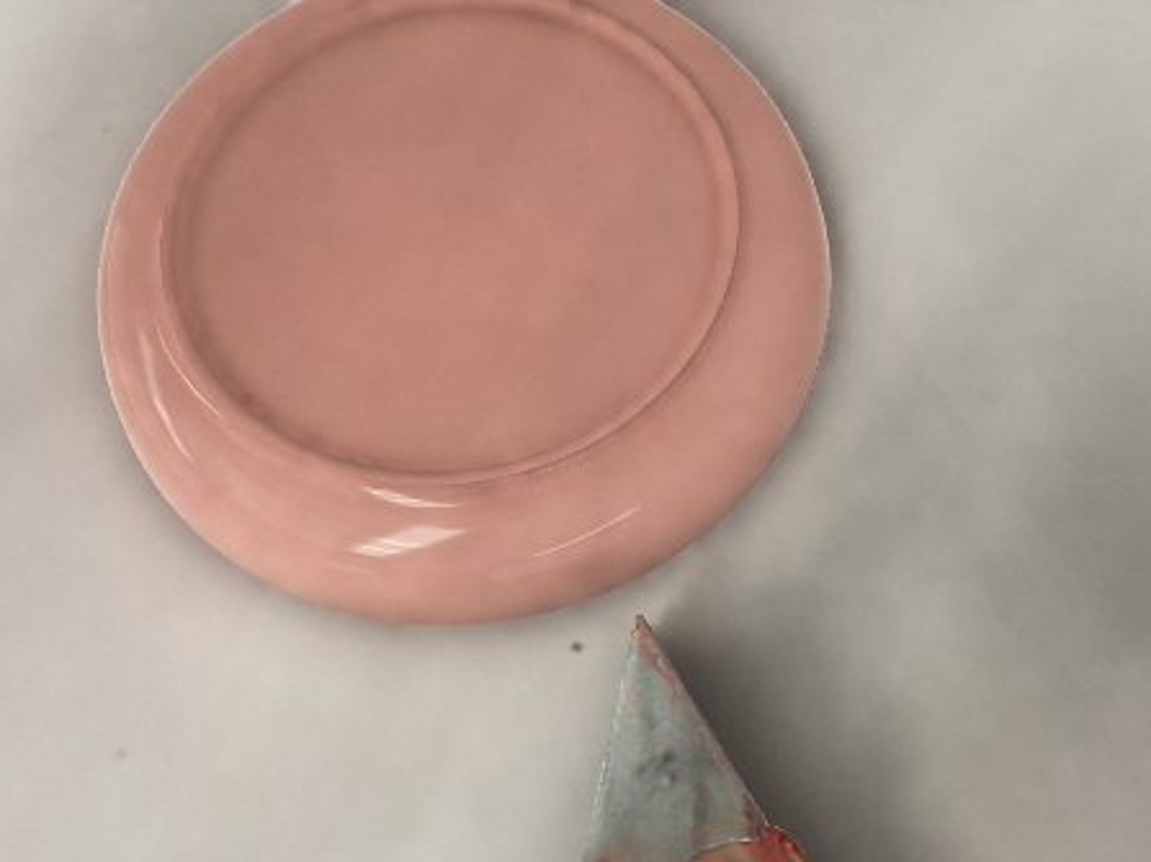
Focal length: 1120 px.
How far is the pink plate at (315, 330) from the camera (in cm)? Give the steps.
Physical size ≈ 18.3 cm
Edge pixels: (98, 312), (829, 312)
Size in pixels = 829 - 98 = 731 px
Distance from the camera = focal length · physical size / size in pixels = 1120 · 18.3 / 731 = 28.0 cm
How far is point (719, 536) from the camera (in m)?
0.28
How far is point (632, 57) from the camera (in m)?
0.30
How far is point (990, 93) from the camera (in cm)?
33.0
